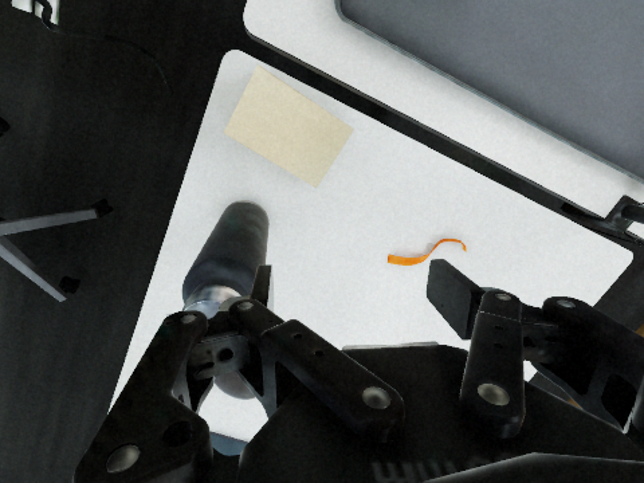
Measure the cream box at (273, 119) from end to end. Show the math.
True size ≈ 13.4 cm
Edge pixels: (240, 98), (335, 158)
Size in pixels = sqrt((335 - 240)^2 + (158 - 98)^2) = 112 px
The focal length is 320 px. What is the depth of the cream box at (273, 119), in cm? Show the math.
Distance from the camera = focal length * true size / size in pixels = 320 * 13.4 / 112 = 38.3 cm
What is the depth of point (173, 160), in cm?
115.9
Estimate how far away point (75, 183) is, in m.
1.160
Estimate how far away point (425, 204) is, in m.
0.501
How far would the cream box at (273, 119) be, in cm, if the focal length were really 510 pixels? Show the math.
Distance from the camera = focal length * true size / size in pixels = 510 * 13.4 / 112 = 61.0 cm
